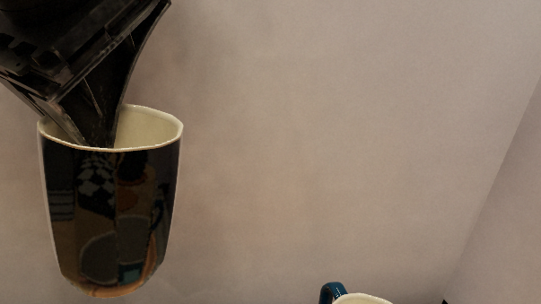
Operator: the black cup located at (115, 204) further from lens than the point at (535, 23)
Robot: no
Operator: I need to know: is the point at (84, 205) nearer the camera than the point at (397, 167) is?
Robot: yes
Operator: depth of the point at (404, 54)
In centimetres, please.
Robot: 41.0 centimetres
